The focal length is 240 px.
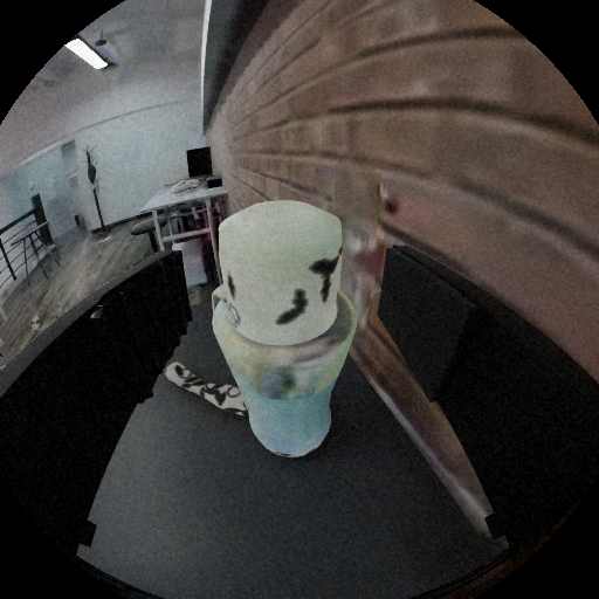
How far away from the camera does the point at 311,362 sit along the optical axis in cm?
11.2

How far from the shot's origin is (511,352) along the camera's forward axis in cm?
2.8

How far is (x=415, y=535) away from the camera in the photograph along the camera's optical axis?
0.417 feet

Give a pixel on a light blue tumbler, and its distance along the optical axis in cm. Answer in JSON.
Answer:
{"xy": [289, 420], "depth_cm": 15.9}

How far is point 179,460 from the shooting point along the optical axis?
0.638 feet

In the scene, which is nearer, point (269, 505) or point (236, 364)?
point (236, 364)

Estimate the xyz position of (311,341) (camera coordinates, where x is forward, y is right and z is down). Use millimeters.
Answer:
(120, 6, 21)

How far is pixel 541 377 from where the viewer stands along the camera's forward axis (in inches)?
0.83

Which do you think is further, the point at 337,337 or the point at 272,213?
the point at 337,337

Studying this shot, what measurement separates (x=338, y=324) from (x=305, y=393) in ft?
0.146

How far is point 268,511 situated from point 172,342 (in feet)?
0.681

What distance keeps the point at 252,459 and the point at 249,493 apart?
38 millimetres

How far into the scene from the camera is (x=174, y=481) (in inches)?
6.84

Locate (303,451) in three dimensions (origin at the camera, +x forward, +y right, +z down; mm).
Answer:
(190, 4, 140)

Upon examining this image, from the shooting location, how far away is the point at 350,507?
16.3cm

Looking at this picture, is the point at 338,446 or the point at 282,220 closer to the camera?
the point at 282,220

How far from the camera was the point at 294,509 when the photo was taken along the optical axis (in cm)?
16.3

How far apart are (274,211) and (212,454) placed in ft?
0.802
